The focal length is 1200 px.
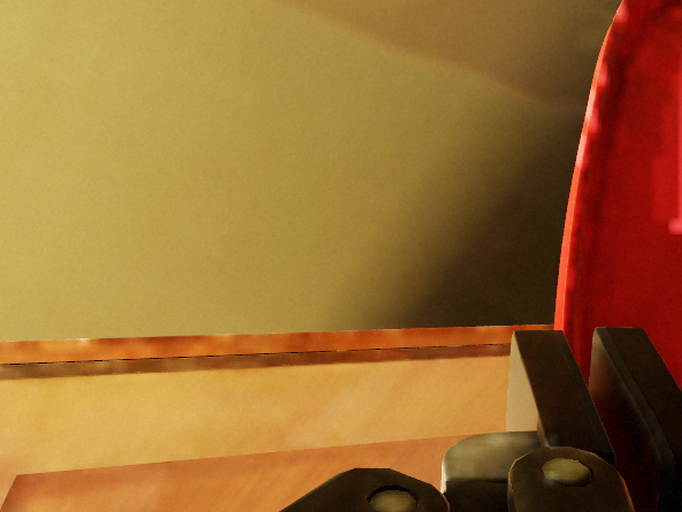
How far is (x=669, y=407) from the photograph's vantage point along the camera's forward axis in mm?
140

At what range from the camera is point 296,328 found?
670mm

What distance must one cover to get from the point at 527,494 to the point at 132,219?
0.52 meters

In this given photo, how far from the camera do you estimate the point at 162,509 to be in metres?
0.44

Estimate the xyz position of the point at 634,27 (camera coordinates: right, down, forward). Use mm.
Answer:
(56, -44, 231)

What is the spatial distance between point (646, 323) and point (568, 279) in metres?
0.02

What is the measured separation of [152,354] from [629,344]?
217mm

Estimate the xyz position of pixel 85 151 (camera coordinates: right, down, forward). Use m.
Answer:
(-0.124, -0.051, 0.586)

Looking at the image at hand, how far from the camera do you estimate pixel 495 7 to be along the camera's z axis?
0.51 m

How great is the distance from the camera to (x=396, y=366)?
39.6 centimetres

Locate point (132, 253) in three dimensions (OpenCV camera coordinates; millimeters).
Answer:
(-110, -1, 636)

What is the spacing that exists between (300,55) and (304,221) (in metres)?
0.10

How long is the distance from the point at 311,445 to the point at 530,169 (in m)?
0.21

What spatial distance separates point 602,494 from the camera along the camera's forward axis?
0.12 m

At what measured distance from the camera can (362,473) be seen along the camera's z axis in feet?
0.40

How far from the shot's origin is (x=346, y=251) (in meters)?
0.62

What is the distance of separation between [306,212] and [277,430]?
21.2cm

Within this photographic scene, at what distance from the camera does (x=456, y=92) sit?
0.54m
